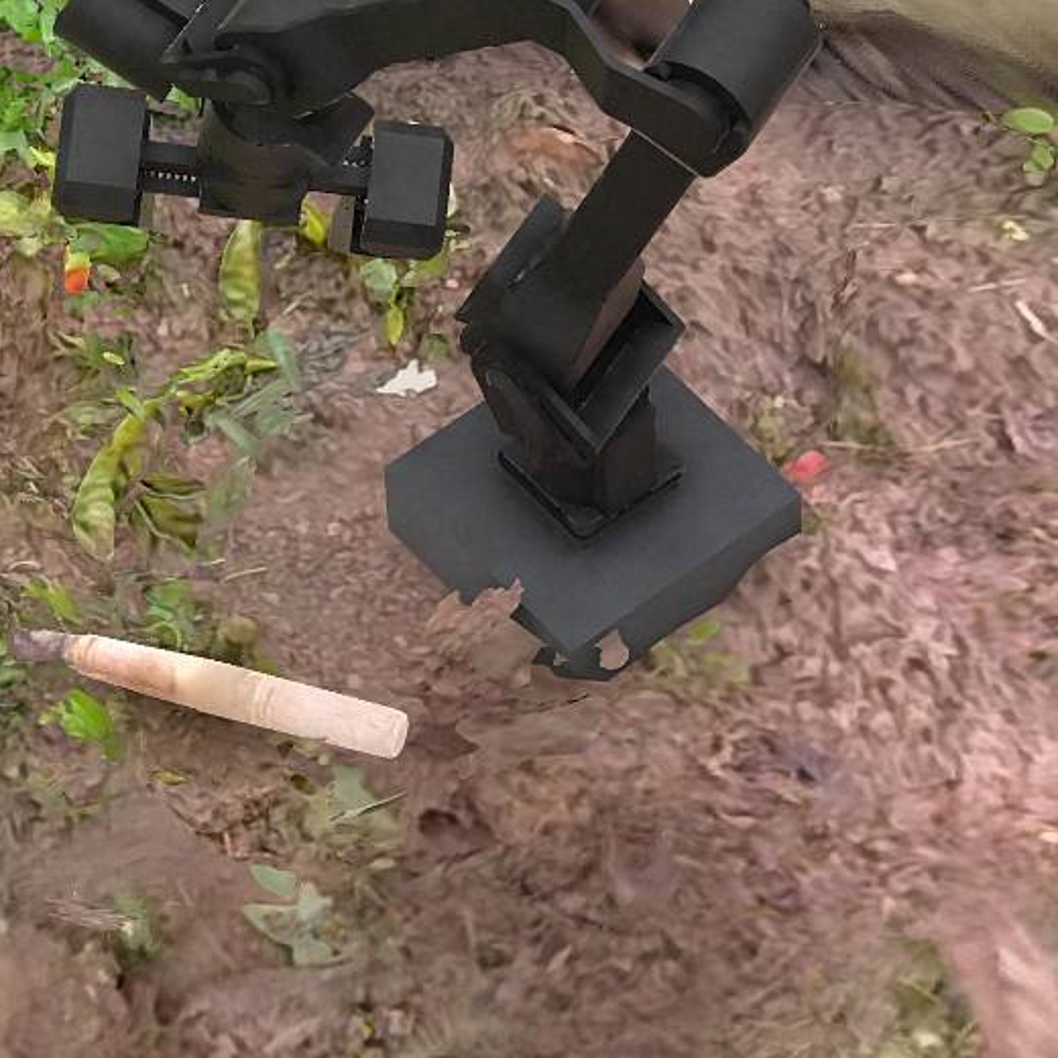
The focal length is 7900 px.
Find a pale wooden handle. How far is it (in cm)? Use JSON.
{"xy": [228, 686], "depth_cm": 370.8}
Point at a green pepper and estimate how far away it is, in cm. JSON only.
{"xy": [239, 261], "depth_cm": 385.4}
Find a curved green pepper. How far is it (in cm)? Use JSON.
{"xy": [131, 450], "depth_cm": 381.2}
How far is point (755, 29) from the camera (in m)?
3.391
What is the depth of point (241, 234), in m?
3.859
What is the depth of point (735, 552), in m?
3.716
